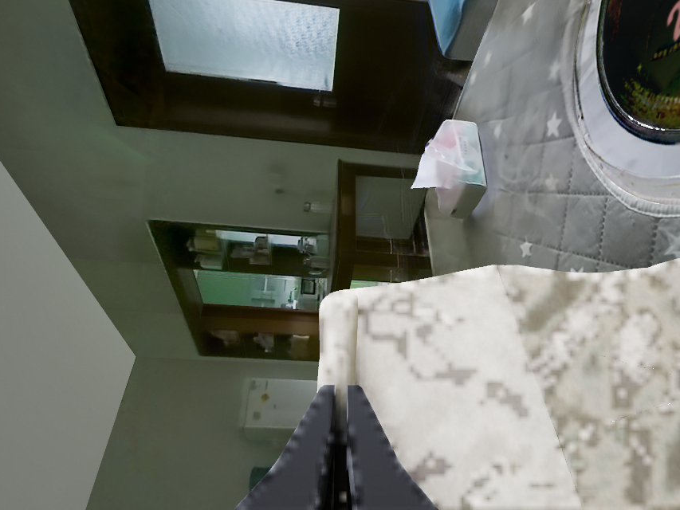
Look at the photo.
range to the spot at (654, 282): 14.0 centimeters
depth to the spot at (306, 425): 7.9 centimeters
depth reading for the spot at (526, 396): 10.7 centimeters
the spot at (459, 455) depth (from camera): 10.1 centimeters
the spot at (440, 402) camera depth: 10.8 centimeters
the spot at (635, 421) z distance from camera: 10.7 centimeters
